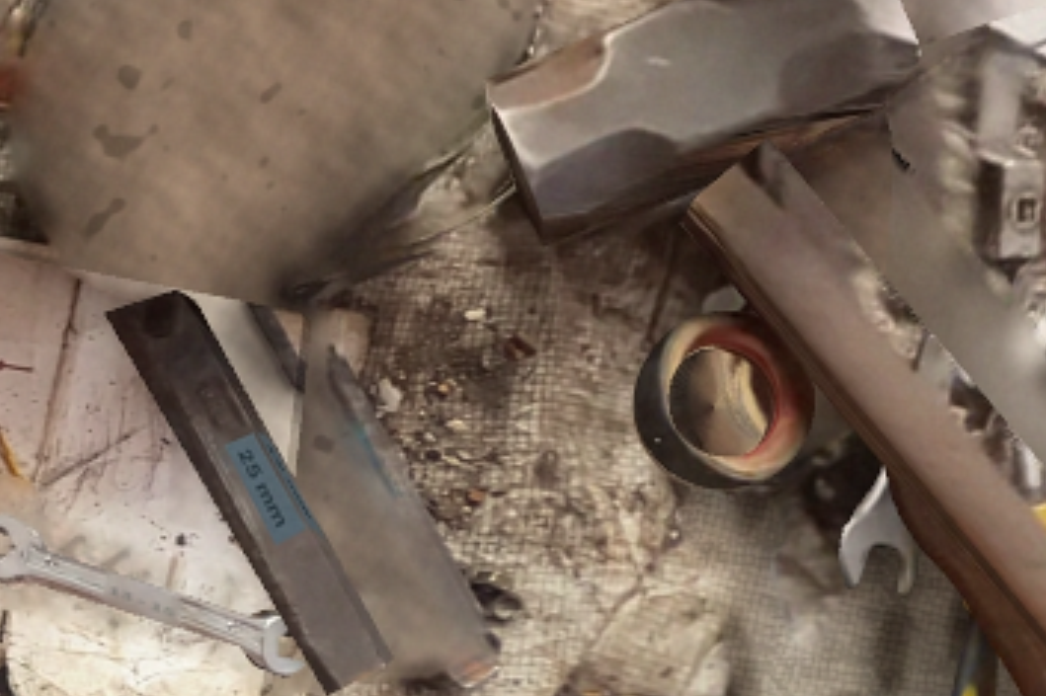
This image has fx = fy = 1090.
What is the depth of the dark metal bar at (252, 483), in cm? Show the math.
Actual size ≈ 13.7 cm
Endpoints: (145, 299), (364, 675)
Size in the image = √((364 - 145)² + (675 - 299)²) = 435 px
Distance from the camera = focal length · actual size / size in the image = 1090 · 13.7 / 435 = 34.3 cm
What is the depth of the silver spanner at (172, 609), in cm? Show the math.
Actual size ≈ 9.3 cm
Endpoints: (9, 550), (277, 648)
Size in the image = √((277 - 9)² + (648 - 550)²) = 285 px
Distance from the camera = focal length · actual size / size in the image = 1090 · 9.3 / 285 = 35.6 cm
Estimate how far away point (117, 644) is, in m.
0.360
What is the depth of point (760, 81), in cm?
33.7
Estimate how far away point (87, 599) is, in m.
0.357
